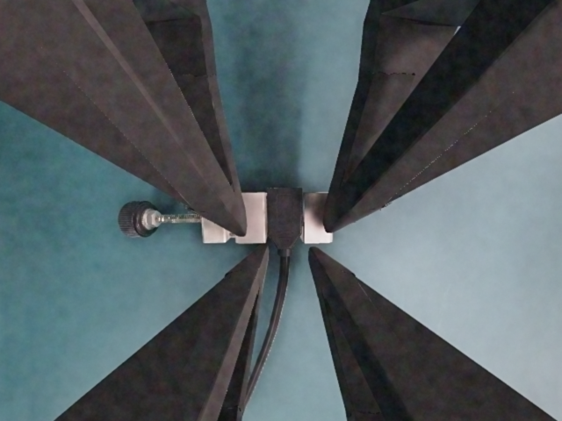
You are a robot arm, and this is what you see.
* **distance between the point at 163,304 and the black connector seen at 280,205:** 4 inches
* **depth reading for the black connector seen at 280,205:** 4 inches
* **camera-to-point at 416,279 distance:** 5 inches
